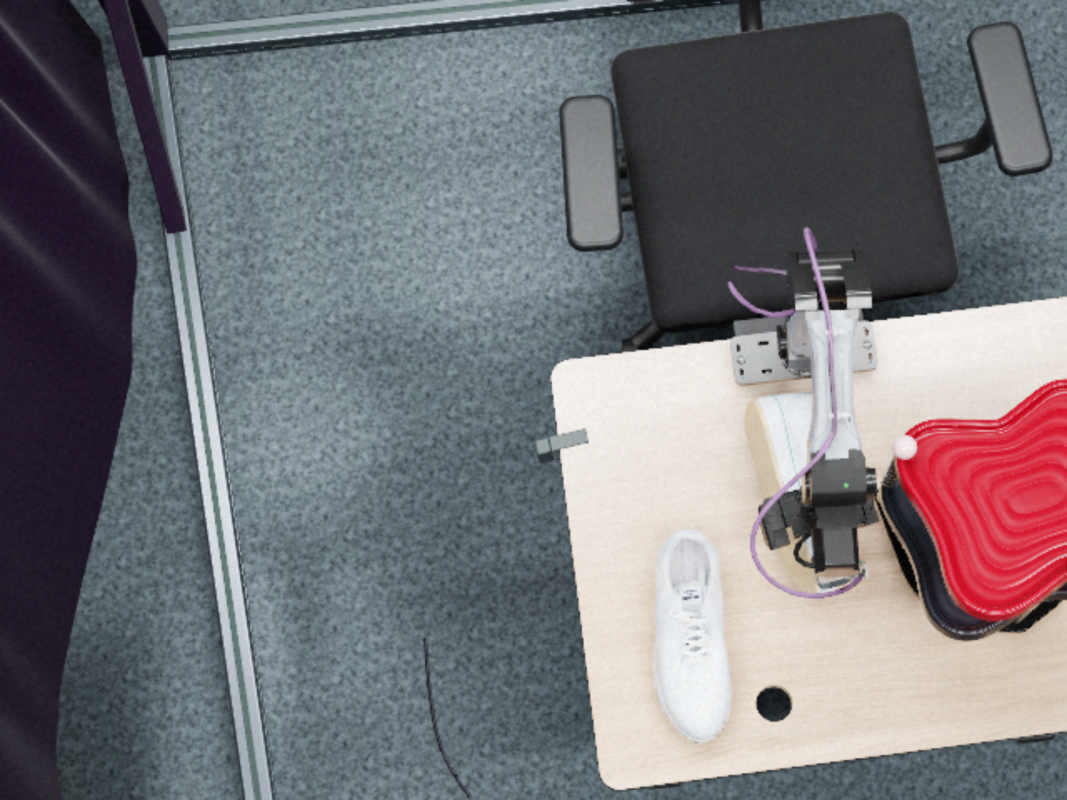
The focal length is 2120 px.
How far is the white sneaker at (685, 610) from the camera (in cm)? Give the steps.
Actual size ≈ 28.1 cm
Opposite edges: (678, 530), (697, 743)
Size in pixels = √((697 − 678)² + (743 − 530)²) = 214 px
Distance from the camera = focal length × actual size ÷ size in pixels = 2120 × 28.1 ÷ 214 = 278.4 cm
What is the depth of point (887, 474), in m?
2.741
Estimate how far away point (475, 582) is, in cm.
349.0
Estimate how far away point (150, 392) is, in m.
3.577
